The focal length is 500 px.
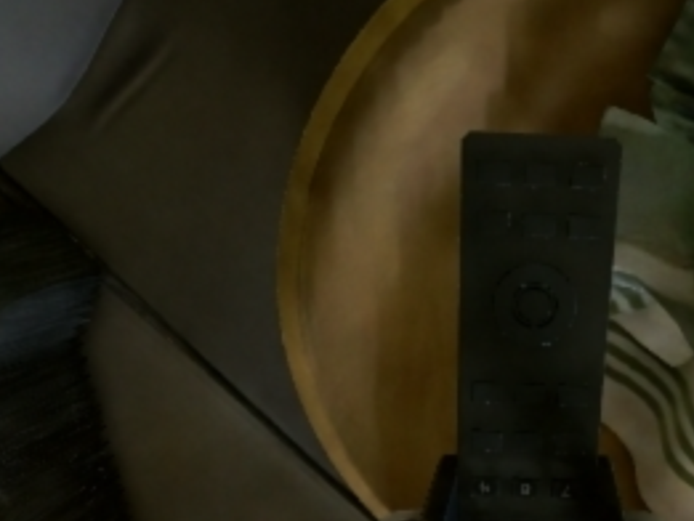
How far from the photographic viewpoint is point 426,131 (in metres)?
0.218

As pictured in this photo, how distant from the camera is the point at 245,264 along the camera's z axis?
1.161 ft

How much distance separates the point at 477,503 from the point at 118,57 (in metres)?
0.325

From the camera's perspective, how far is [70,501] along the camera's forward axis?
39.0 centimetres

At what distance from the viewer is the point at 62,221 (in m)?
0.411

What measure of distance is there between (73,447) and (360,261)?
269mm

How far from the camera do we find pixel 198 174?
0.356 metres

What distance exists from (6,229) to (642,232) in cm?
35.7

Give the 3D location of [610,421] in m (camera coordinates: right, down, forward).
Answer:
(0.151, 0.092, 0.248)

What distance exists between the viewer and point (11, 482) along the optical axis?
0.371 metres

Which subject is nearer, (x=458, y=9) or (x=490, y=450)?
(x=490, y=450)

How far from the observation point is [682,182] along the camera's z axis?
157 mm

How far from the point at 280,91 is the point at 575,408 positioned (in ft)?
0.832

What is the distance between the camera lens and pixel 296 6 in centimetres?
31.5

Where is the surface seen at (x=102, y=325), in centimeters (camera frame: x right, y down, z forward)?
(-14.0, 4.9, 41.0)

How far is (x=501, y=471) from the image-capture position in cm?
13.9

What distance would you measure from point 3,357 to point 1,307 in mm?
34

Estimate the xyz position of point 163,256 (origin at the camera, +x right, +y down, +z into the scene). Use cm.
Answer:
(-9.6, 0.3, 38.2)

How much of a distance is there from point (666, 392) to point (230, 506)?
322mm
